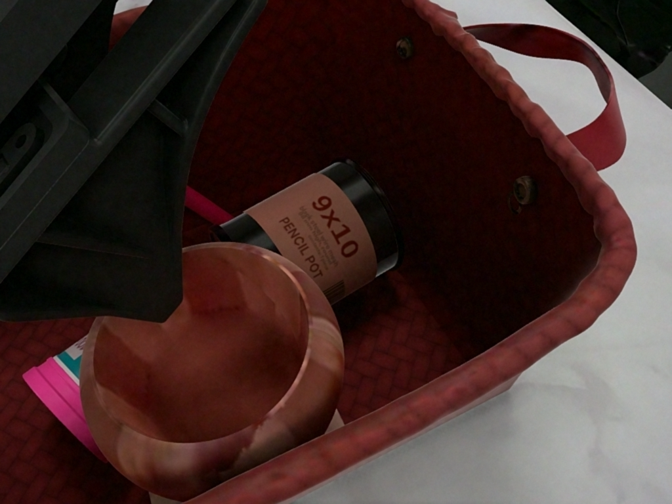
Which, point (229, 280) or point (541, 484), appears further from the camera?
point (541, 484)

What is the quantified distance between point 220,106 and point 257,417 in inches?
8.22

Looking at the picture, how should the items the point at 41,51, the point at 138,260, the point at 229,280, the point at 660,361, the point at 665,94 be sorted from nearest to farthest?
the point at 41,51 < the point at 138,260 < the point at 229,280 < the point at 660,361 < the point at 665,94

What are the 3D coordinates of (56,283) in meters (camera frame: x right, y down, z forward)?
(-0.079, 0.009, 0.138)

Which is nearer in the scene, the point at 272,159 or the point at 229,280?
the point at 229,280

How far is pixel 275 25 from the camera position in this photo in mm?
303

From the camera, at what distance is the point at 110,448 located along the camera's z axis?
0.157 meters

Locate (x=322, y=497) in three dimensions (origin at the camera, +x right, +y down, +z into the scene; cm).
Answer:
(-0.8, 14.2, 28.4)

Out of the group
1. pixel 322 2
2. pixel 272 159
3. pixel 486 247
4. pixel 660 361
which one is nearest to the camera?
pixel 486 247

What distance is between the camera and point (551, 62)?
509 millimetres

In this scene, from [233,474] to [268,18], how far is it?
0.256 metres

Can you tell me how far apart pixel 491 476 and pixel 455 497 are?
0.084ft

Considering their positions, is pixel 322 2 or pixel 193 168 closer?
pixel 322 2

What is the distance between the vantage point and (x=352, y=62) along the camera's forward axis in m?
0.316

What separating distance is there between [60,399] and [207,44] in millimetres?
213

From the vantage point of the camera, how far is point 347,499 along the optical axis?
0.283 metres

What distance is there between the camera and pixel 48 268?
0.134 metres

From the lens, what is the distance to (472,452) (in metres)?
0.296

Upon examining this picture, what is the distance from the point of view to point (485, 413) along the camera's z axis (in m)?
0.309

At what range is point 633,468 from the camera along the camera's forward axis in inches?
11.37

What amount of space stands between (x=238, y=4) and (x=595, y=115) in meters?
0.446

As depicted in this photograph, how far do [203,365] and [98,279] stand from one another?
90mm

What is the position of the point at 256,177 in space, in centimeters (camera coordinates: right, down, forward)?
(-6.4, -6.0, 39.5)
